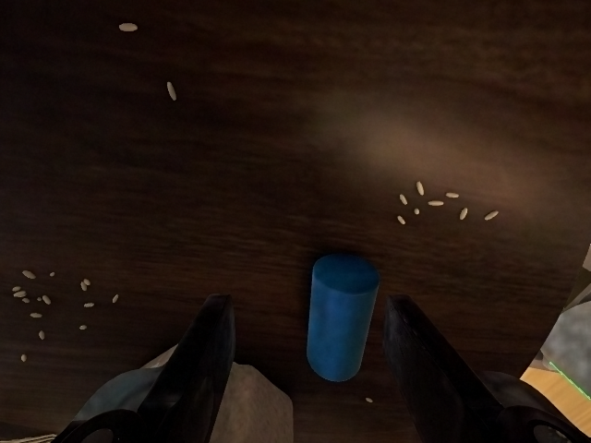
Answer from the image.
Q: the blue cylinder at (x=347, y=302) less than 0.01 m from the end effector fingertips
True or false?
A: False.
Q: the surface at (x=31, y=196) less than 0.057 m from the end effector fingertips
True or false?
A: False.
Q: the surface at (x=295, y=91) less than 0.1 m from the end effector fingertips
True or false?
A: True.
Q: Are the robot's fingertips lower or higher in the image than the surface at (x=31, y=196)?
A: Lower.
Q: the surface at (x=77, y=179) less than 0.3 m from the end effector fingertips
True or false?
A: True.
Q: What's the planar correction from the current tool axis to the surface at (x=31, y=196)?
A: Left 0.125 m / up 0.034 m.
